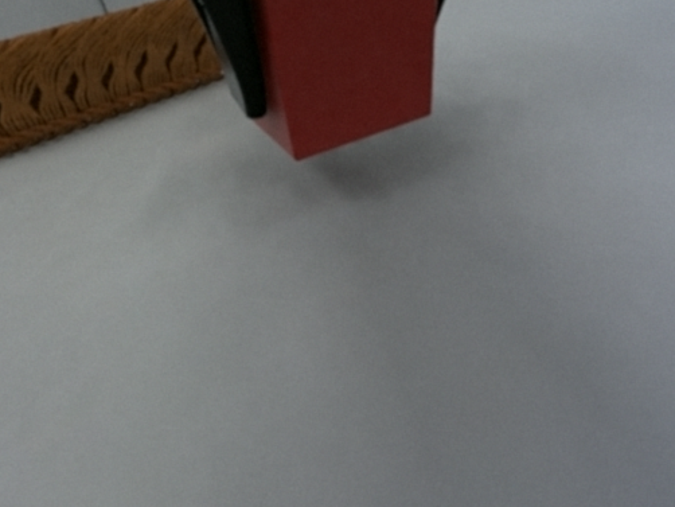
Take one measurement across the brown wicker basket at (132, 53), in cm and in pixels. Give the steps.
Physical size ≈ 7.0 cm
Opposite edges: (28, 33), (55, 138)
Apparent size = √((55 - 28)² + (138 - 33)²) = 108 px
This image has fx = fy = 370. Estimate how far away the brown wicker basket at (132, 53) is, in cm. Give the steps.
Depth = focal length · physical size / apparent size = 370 · 7.0 / 108 = 24.0 cm
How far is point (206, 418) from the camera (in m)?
0.072
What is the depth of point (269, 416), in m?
0.070
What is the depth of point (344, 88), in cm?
9.7
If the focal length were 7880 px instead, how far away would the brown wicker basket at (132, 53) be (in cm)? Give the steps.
Depth = focal length · physical size / apparent size = 7880 · 7.0 / 108 = 510.7 cm
